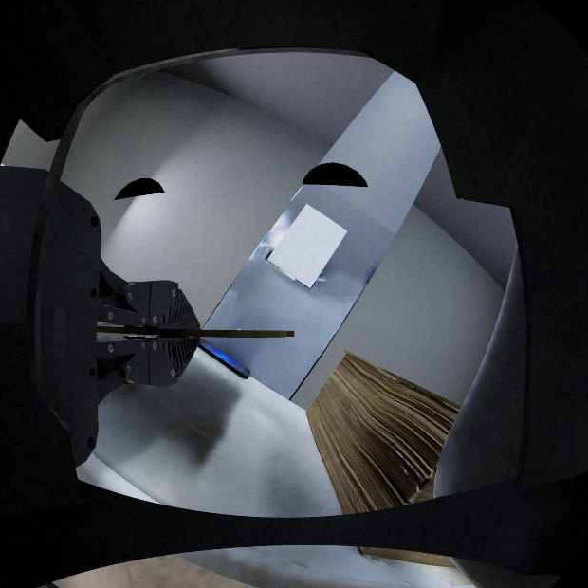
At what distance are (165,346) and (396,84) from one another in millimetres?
1293

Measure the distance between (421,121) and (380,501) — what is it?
1.197 metres

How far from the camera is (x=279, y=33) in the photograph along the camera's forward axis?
0.021m

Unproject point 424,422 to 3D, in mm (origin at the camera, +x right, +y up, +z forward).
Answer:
(169, -161, 297)

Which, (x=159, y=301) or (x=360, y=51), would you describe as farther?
(x=159, y=301)

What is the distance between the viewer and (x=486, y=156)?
0.017 metres

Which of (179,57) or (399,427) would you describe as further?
(399,427)

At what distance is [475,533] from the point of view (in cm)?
0.9

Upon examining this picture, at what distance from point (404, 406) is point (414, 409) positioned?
2.5 cm

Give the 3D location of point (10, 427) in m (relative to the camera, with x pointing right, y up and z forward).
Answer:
(-0.022, -0.011, 0.011)

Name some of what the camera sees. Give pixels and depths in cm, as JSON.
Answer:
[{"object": "black phone", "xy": [229, 360], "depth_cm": 70.5}]

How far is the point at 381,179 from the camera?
0.834 m

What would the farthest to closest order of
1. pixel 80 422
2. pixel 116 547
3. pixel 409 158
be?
pixel 409 158
pixel 80 422
pixel 116 547

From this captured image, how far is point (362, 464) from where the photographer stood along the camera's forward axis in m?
0.352

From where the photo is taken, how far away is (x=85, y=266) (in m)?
0.064

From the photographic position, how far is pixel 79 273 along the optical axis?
6.1cm

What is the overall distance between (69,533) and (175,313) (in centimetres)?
16.6

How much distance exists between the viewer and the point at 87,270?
2.56 inches
